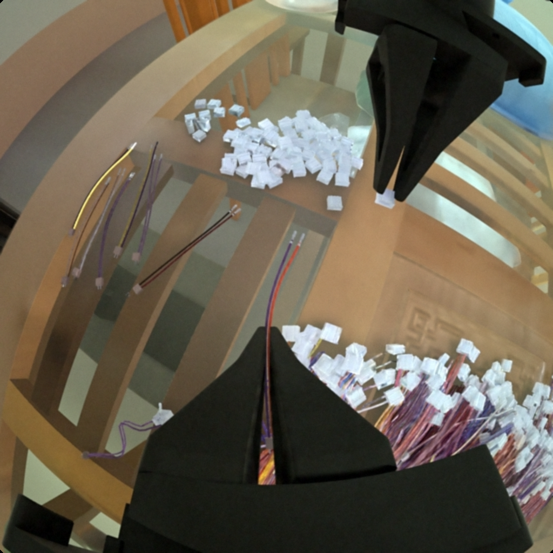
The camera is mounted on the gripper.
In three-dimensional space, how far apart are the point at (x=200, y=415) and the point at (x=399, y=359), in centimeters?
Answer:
13.3
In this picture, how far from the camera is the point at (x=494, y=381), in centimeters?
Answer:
12.7
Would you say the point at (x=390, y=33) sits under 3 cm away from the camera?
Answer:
no
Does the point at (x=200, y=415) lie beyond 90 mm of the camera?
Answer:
no
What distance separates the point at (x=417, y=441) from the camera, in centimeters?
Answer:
13.8
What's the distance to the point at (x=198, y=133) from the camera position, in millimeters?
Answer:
192
